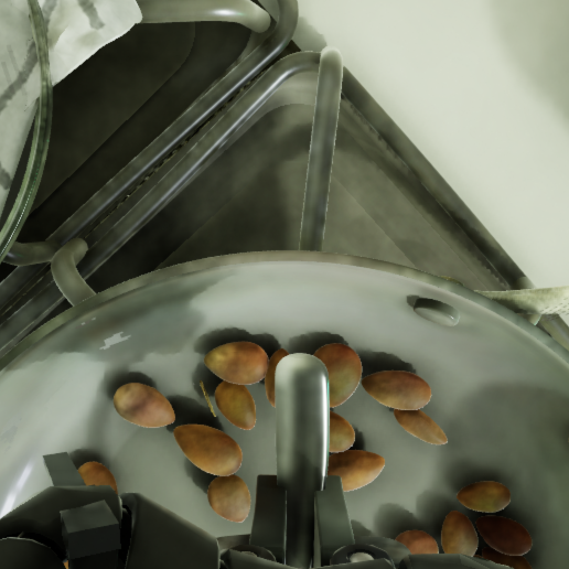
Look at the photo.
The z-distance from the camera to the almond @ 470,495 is 20.6 cm.
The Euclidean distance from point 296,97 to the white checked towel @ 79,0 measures 8.3 cm.
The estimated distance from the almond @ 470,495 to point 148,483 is 9.7 cm.
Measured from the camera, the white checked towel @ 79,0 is 18.2 cm away.
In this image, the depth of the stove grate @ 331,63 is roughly 20.0 cm.
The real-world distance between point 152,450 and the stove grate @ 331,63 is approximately 12.7 cm.
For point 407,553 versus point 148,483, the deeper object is point 148,483.
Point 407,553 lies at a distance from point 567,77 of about 16.9 cm.
